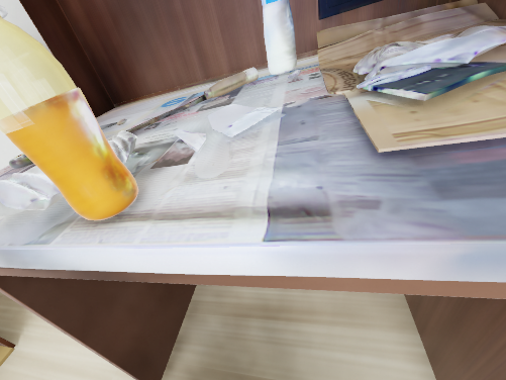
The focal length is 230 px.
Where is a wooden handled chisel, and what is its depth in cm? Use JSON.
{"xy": [220, 90], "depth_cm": 44.8}
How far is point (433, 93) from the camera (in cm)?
18.1
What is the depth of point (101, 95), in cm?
72.9
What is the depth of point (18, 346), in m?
1.111
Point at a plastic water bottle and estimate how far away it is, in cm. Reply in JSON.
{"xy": [280, 26], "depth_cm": 44.4}
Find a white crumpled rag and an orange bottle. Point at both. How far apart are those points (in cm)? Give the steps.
White crumpled rag: at (420, 53), depth ≈ 22.2 cm
Orange bottle: at (28, 100), depth ≈ 13.9 cm
Difference across the image ≈ 31.8 cm
Depth difference = 22.2 - 13.9 = 8.3 cm
Distance = √(difference across the image² + depth difference²) = √(31.8² + 8.3²) = 32.9 cm
